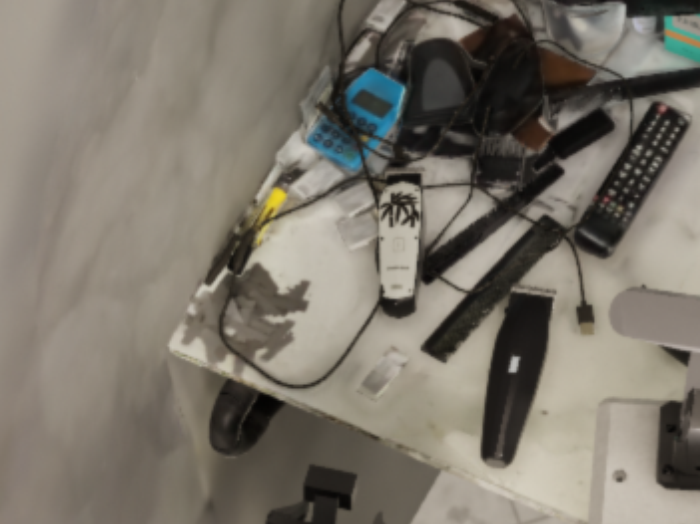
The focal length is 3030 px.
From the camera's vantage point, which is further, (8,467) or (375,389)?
(375,389)

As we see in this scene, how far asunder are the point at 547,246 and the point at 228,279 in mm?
308

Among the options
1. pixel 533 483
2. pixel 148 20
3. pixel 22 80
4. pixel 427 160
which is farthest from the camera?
pixel 427 160

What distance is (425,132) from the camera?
9.766 feet

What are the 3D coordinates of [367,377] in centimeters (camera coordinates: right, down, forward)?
(1.7, 10.9, 283.9)

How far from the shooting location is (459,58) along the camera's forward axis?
117.11 inches

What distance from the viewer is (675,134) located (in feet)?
9.605

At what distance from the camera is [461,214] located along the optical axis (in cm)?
292.8

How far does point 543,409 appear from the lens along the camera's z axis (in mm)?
2808

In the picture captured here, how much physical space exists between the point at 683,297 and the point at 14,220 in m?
0.712

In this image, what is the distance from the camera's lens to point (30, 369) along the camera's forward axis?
2.613 m

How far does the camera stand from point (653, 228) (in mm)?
2901

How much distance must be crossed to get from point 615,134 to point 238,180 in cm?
37.4

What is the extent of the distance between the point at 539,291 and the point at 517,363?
0.294 ft

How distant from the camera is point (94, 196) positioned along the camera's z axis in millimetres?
2597

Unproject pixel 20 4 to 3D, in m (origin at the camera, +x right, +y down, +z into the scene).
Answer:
(-0.253, -0.198, 2.330)

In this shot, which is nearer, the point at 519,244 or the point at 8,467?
the point at 8,467
